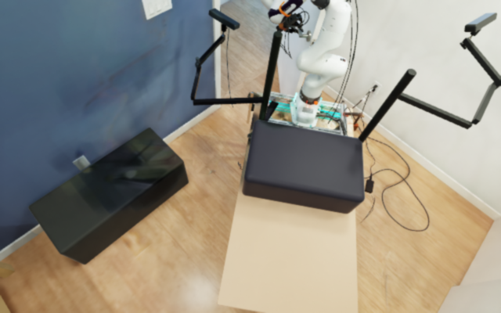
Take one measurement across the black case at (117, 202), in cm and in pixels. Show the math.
Physical size ~ 50.4 cm
Edges: (91, 164), (134, 226)
Apparent size = sqrt((134 - 91)**2 + (226 - 164)**2) = 75 px
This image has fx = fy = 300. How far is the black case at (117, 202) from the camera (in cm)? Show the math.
Distance = focal length * physical size / apparent size = 300 * 50.4 / 75 = 201.6 cm
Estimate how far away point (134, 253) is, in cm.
201.9
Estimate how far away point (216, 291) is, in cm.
194.7
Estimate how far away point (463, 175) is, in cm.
233.9
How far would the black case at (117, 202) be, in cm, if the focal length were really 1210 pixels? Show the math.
Distance = focal length * physical size / apparent size = 1210 * 50.4 / 75 = 813.1 cm
